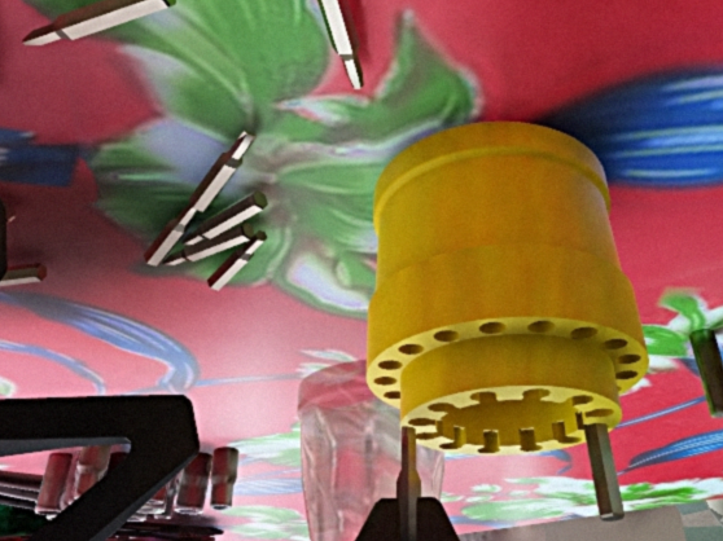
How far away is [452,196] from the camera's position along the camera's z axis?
0.12 m

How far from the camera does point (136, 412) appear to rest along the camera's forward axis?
6.74 inches

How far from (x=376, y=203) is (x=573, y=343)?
0.05 m

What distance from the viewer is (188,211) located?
149mm

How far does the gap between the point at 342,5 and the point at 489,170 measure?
1.53 inches

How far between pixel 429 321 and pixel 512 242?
1.9 centimetres

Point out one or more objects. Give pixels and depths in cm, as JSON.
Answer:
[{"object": "yellow tiered screwdriver bit holder", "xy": [552, 334], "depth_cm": 10.9}]

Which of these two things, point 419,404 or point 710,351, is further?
point 710,351

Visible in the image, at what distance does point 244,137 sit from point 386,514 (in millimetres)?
71

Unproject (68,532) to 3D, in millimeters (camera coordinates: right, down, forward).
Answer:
(-62, 56, 160)

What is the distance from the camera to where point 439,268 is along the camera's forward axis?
0.11m

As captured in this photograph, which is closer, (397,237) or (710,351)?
(397,237)

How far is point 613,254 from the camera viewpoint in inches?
4.76

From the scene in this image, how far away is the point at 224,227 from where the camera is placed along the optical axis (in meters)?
0.15

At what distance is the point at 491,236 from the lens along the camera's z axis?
0.369 ft

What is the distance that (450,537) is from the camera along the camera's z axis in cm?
8.8

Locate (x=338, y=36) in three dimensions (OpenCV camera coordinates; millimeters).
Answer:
(-3, -36, 104)
